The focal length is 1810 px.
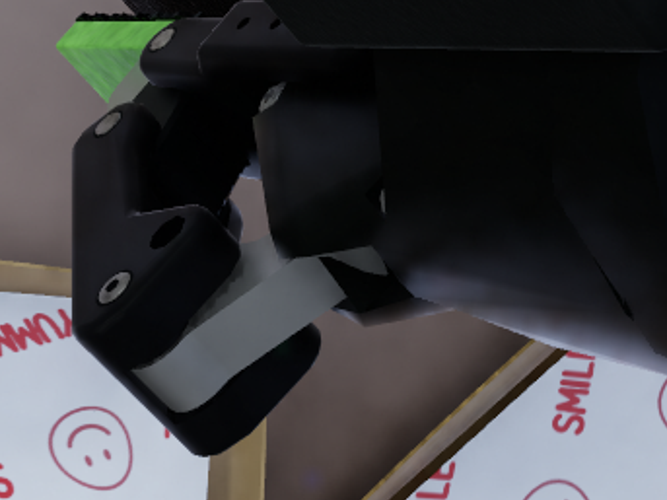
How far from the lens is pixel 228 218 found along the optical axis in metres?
0.280

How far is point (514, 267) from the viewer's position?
199 millimetres

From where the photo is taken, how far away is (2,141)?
1.337ft

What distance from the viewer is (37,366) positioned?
1.304ft

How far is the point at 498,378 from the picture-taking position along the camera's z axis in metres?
0.388

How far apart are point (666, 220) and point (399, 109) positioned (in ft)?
0.133

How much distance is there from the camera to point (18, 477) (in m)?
0.405

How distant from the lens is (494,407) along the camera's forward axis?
1.374 ft

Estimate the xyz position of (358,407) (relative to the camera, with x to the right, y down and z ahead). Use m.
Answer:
(0.006, 0.036, 0.416)

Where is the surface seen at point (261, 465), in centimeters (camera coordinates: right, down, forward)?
(-1.5, 4.5, 37.8)

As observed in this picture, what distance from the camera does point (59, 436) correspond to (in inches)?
15.91

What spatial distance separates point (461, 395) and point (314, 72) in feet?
0.624

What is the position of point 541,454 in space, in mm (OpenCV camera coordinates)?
(46, 45, 409)

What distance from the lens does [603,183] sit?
0.578 ft

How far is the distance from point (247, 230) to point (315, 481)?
5.9 centimetres
